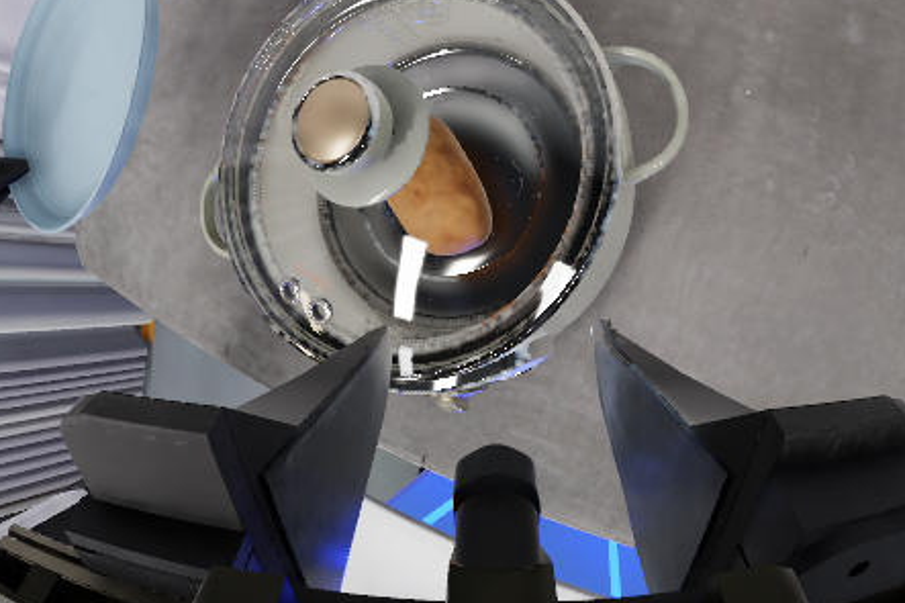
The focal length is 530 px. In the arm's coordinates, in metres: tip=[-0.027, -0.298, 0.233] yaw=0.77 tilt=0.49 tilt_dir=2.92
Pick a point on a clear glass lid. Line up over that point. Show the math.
Clear glass lid: pixel (364, 115)
Going straight down, the gripper lands at: (566, 310)
Gap right in the picture ≈ -0.072 m
Gap up in the picture ≈ 0.082 m
Picture right, in the arm's axes = (cos(yaw), sin(yaw)) = (cos(0.77), sin(0.77)) = (0.718, 0.696)
Picture up, in the arm's axes = (-sin(yaw), cos(yaw)) = (-0.696, 0.718)
Move = gap right * picture right + gap up * picture up = -0.072 * (0.718, 0.696) + 0.082 * (-0.696, 0.718) = (-0.109, 0.009) m
Target = tip + move = (-0.027, -0.298) + (-0.109, 0.009) = (-0.136, -0.289) m
Distance to move = sqrt((-0.109)^2 + 0.009^2) = 0.109 m
Lined up before moving (within 0.02 m)? 0.109 >= 0.02, so no
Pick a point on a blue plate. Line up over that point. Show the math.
Blue plate: pixel (107, 80)
Going straight down, the gripper lands at: (566, 310)
Gap right in the picture ≈ -0.269 m
Gap up in the picture ≈ 0.131 m
Picture right, in the arm's axes = (cos(yaw), sin(yaw)) = (cos(0.77), sin(0.77)) = (0.718, 0.696)
Picture up, in the arm's axes = (-sin(yaw), cos(yaw)) = (-0.696, 0.718)
Move = gap right * picture right + gap up * picture up = -0.269 * (0.718, 0.696) + 0.131 * (-0.696, 0.718) = (-0.284, -0.093) m
Target = tip + move = (-0.027, -0.298) + (-0.284, -0.093) = (-0.311, -0.391) m
Distance to move = sqrt((-0.284)^2 + (-0.093)^2) = 0.299 m
Lined up before moving (within 0.02 m)? 0.299 >= 0.02, so no
